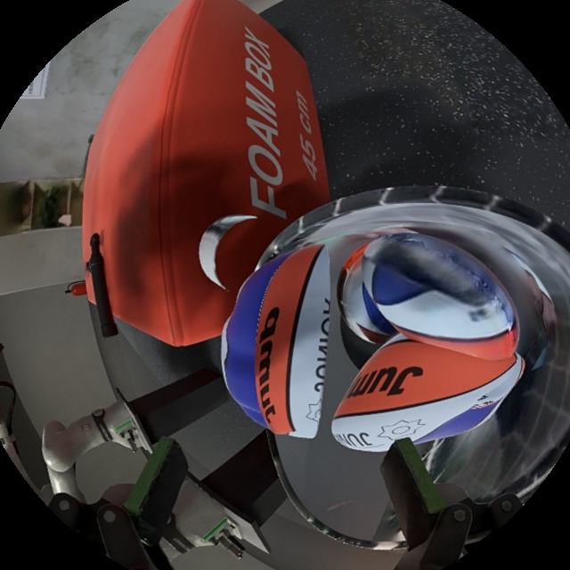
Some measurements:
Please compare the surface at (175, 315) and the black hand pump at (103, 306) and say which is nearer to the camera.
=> surface at (175, 315)
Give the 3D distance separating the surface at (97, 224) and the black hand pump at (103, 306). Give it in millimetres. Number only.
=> 227
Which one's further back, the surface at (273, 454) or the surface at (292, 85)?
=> surface at (292, 85)
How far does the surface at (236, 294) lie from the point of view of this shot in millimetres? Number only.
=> 264
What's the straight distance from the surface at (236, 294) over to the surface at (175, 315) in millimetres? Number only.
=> 83
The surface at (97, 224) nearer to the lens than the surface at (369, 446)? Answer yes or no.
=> No
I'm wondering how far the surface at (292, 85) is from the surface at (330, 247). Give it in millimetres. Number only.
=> 442
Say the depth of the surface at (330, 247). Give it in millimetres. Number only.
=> 263
